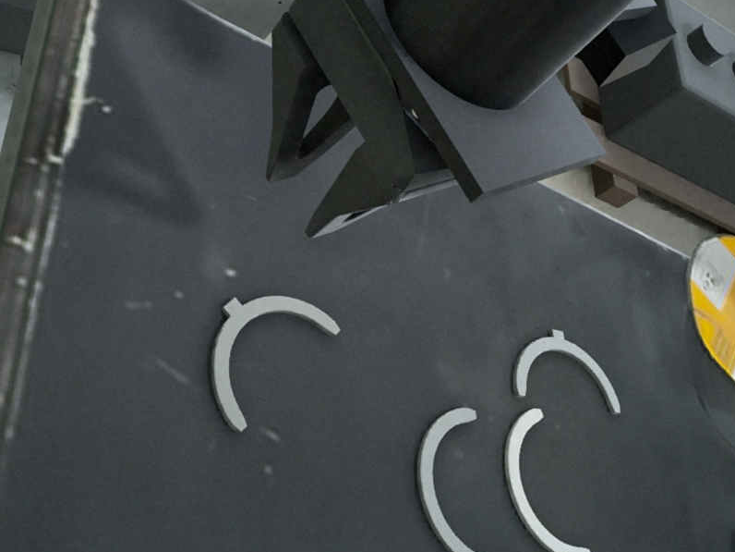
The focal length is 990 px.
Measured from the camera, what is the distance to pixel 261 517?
0.358m

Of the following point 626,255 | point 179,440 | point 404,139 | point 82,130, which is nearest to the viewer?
point 404,139

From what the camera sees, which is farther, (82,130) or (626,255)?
(626,255)

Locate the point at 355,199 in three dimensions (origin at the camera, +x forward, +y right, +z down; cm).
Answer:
(31.6, -0.4, -2.5)

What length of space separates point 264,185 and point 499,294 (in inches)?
5.29

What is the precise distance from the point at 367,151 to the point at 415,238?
0.174 meters

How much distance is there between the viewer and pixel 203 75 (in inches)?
16.98

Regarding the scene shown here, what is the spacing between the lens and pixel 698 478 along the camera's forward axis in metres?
0.521

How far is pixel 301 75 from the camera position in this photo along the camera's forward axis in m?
0.306

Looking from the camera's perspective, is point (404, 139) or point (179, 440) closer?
point (404, 139)

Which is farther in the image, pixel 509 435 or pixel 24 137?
pixel 509 435

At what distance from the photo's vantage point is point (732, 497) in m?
0.531

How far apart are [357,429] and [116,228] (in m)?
0.124

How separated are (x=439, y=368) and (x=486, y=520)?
0.224 feet

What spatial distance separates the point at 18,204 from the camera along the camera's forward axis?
347 millimetres

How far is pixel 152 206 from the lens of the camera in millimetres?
385

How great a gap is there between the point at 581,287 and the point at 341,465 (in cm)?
20.0

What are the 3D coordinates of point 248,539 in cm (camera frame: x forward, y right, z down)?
(35.1, -4.2, 9.4)

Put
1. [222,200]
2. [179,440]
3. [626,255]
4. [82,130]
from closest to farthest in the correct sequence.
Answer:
[179,440], [82,130], [222,200], [626,255]

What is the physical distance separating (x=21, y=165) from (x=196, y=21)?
123 millimetres

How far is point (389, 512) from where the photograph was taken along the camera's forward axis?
39.3 centimetres

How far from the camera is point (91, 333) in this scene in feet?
1.133

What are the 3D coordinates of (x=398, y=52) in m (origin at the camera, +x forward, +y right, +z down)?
(0.281, 0.009, -0.063)
